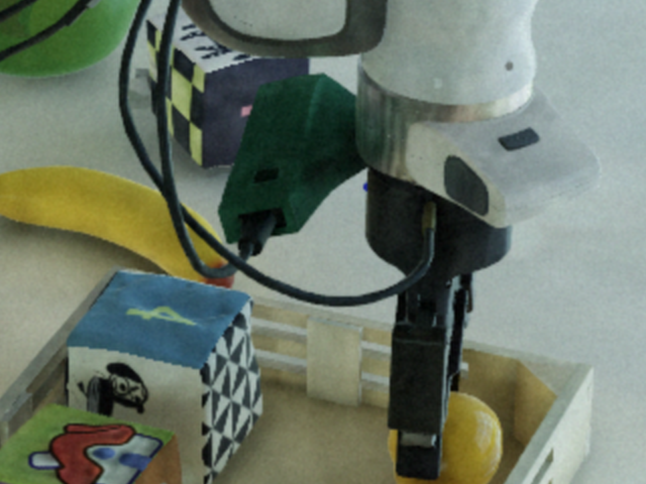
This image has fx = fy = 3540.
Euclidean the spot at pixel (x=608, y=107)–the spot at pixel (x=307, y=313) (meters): 0.39
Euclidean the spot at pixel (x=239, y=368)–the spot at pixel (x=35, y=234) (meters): 0.28
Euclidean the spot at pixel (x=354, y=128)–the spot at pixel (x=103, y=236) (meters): 0.36
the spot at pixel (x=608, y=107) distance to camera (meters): 2.26
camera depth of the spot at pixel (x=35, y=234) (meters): 2.12
